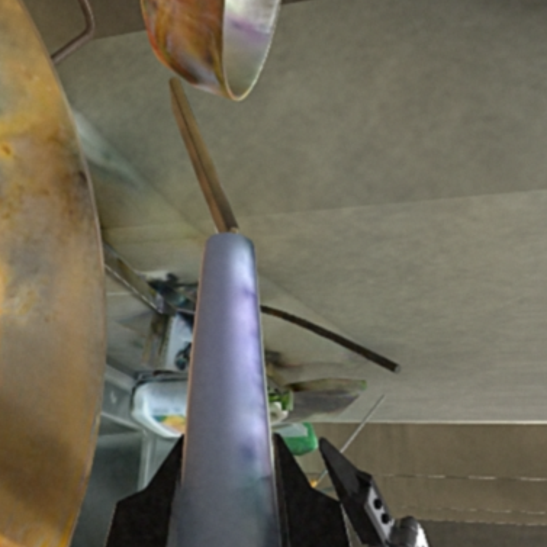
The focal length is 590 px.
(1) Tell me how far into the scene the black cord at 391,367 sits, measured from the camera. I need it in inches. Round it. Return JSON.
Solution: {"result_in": 20}
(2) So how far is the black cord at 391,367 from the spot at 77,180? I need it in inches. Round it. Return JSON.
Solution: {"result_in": 12}
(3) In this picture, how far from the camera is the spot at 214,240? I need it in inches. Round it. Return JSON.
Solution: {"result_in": 7}
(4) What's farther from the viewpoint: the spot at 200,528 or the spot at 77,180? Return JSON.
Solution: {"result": "spot at 77,180"}
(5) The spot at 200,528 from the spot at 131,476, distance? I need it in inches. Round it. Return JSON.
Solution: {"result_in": 36}
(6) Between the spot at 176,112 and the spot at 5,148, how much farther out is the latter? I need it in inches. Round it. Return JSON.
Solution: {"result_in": 10}
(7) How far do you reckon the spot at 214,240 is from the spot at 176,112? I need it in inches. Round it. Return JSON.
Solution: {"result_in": 3}
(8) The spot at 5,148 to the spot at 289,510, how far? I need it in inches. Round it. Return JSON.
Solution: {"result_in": 17}
